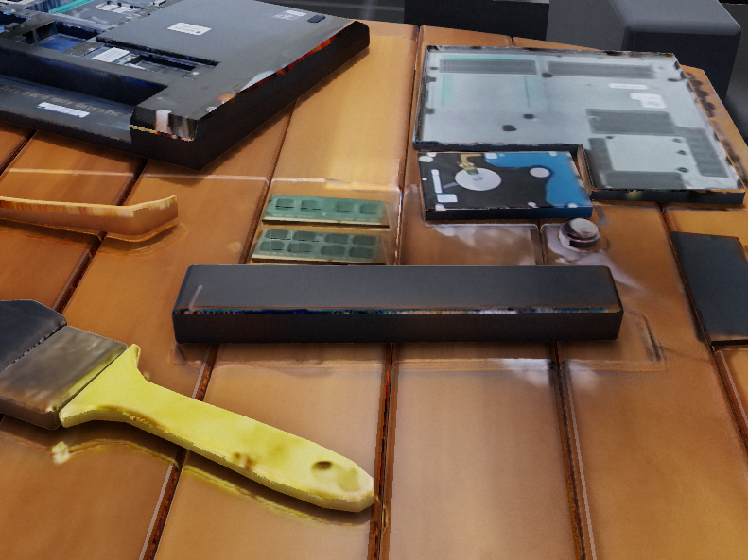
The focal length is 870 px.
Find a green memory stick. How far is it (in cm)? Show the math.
Pixel: (325, 252)
Opposite edges: (257, 244), (383, 250)
Size in pixels = √((383 − 257)² + (250 − 244)²) = 126 px
Real size ≈ 6.8 cm
Depth = focal length × real size ÷ size in pixels = 870 × 6.8 ÷ 126 = 47.0 cm
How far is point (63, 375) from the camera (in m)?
0.366
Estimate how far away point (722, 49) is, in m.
1.450
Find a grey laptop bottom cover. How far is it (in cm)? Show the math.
Pixel: (626, 155)
Opposite edges: (415, 117), (713, 129)
Size in pixels = √((713 − 415)² + (129 − 117)²) = 298 px
Real size ≈ 20.9 cm
Depth = focal length × real size ÷ size in pixels = 870 × 20.9 ÷ 298 = 61.0 cm
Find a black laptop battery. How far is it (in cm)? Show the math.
Pixel: (462, 294)
Opposite edges: (173, 304), (621, 304)
Size in pixels = 621 − 173 = 448 px
Real size ≈ 20.8 cm
Depth = focal length × real size ÷ size in pixels = 870 × 20.8 ÷ 448 = 40.4 cm
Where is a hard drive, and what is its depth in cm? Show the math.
Pixel: (538, 182)
Opposite edges: (419, 186), (583, 184)
Size in pixels = √((583 − 419)² + (186 − 184)²) = 164 px
Real size ≈ 10.0 cm
Depth = focal length × real size ÷ size in pixels = 870 × 10.0 ÷ 164 = 53.0 cm
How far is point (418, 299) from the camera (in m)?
0.411
